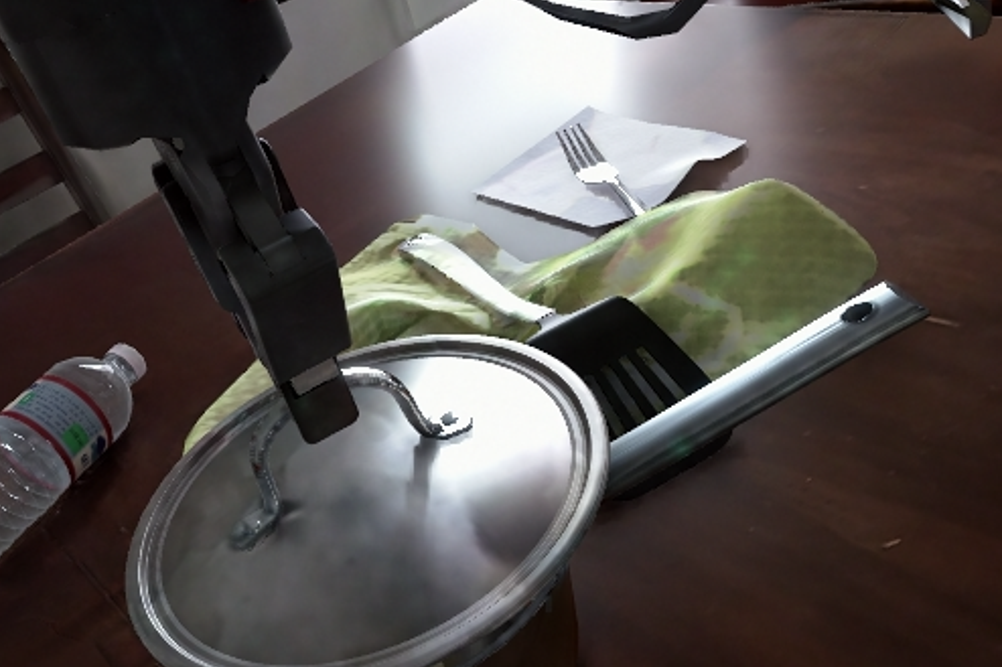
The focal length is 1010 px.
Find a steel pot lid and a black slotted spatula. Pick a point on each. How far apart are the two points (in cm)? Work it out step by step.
Steel pot lid: pixel (232, 530), depth ≈ 38.6 cm
Black slotted spatula: pixel (587, 341), depth ≈ 52.3 cm
Offset in the image plane ≈ 18.1 cm
Depth offset = 52.3 - 38.6 = 13.7 cm
Distance = √(offset in the image plane² + depth offset²) = √(18.1² + 13.7²) = 22.7 cm
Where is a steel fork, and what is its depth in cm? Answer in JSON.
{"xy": [603, 173], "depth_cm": 75.7}
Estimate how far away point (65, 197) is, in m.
1.56
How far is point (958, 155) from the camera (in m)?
0.64
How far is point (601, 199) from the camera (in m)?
0.73
